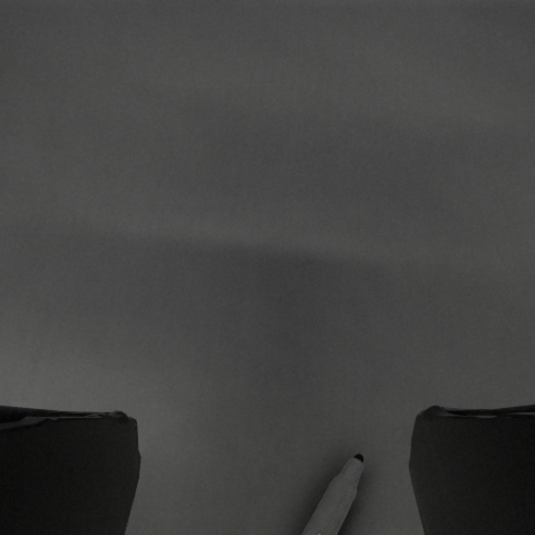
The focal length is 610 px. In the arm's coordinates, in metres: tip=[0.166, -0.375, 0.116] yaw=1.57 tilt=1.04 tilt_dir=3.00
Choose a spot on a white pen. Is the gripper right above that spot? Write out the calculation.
White pen: pixel (334, 494)
Going straight down, the gripper lands at: (188, 517)
Gap right in the picture ≈ 0.041 m
Gap up in the picture ≈ 0.006 m
Picture right, in the arm's axes = (cos(yaw), sin(yaw)) = (cos(1.57), sin(1.57)) = (0.001, 1.000)
Picture up, in the arm's axes = (-sin(yaw), cos(yaw)) = (-1.000, 0.001)
Move = gap right × picture right + gap up × picture up = 0.041 × (0.001, 1.000) + 0.006 × (-1.000, 0.001) = (-0.006, 0.041) m
Target = tip + move = (0.166, -0.375) + (-0.006, 0.041) = (0.160, -0.334) m
Distance to move = √((-0.006)² + 0.041²) = 0.041 m
Lined up (within 0.02 m)? 0.041 ≥ 0.02, so no
